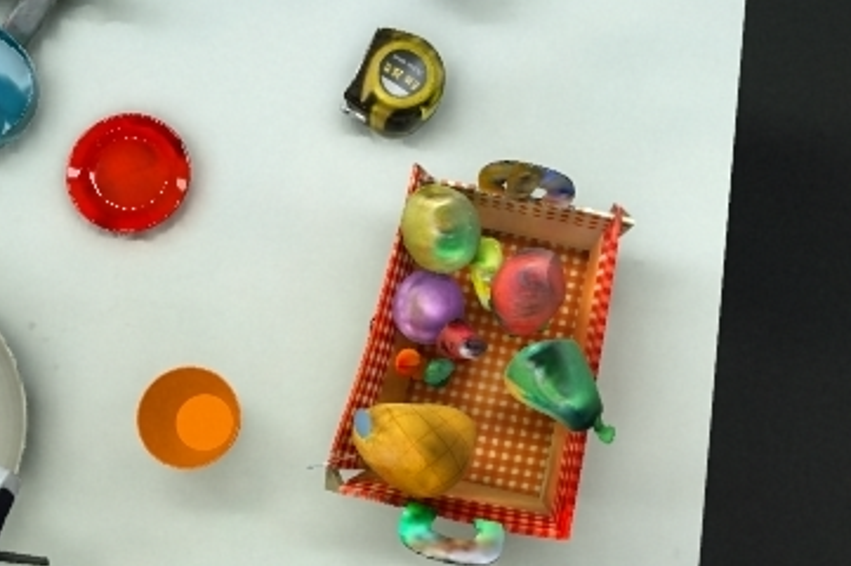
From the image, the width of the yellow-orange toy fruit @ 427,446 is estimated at 85 mm.
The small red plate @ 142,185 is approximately 100 mm in width.
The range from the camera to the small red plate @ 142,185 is 1250 mm.
